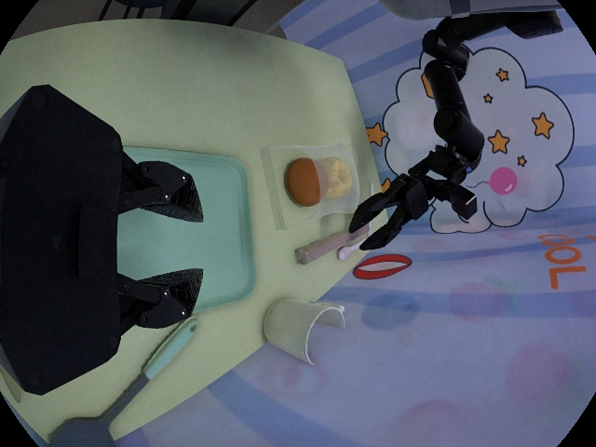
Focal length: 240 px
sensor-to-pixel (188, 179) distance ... 15 centimetres
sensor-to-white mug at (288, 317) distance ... 35 centimetres
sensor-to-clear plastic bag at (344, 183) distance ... 45 centimetres
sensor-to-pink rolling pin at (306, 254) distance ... 42 centimetres
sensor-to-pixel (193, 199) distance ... 16 centimetres
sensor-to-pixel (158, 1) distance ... 44 centimetres
